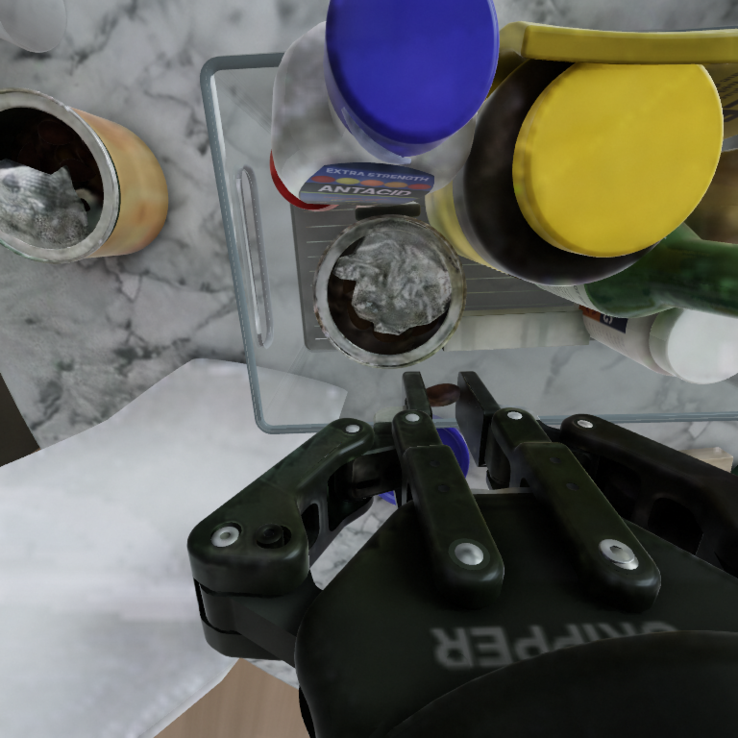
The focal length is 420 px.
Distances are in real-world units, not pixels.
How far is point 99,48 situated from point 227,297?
6.44 inches

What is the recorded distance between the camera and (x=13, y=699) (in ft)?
0.342

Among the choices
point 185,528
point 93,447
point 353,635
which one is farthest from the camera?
point 93,447

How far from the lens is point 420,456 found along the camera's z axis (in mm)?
98

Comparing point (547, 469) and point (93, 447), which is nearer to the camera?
point (547, 469)

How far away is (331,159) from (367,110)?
0.115ft

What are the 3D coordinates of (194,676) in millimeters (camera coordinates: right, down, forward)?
(-49, 87, 118)

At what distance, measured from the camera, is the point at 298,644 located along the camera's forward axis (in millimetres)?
67

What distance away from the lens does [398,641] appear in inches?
2.51

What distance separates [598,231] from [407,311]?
0.132 m

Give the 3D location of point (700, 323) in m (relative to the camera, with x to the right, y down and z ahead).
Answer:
(0.157, -0.022, 0.198)

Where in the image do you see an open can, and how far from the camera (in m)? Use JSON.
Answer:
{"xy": [125, 170], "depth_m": 0.234}

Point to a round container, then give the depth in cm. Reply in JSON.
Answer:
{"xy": [420, 265], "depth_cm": 23.4}

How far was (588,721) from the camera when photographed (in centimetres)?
3.3

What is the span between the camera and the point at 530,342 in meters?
0.286

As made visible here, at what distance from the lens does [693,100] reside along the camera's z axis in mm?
114

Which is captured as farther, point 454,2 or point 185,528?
point 185,528

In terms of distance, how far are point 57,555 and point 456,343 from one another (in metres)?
0.236

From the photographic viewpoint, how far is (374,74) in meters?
0.091
